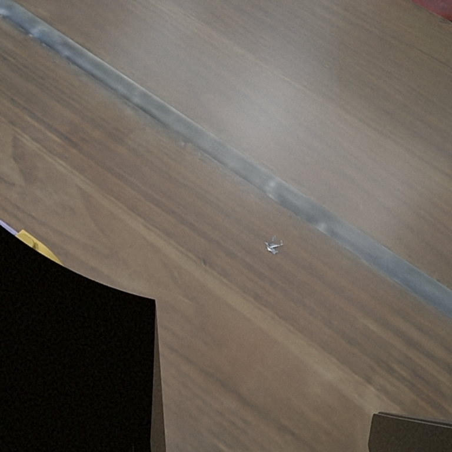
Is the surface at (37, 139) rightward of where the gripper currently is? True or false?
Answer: false
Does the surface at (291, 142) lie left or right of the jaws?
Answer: My answer: right.
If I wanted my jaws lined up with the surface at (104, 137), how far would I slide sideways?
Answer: Close to 7.9 centimeters to the left.
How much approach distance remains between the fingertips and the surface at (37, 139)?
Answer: About 22.4 centimeters, forward only.
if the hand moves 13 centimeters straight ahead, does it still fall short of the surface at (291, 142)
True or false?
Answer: true
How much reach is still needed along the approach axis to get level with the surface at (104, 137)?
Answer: That'd be 23.3 centimeters.
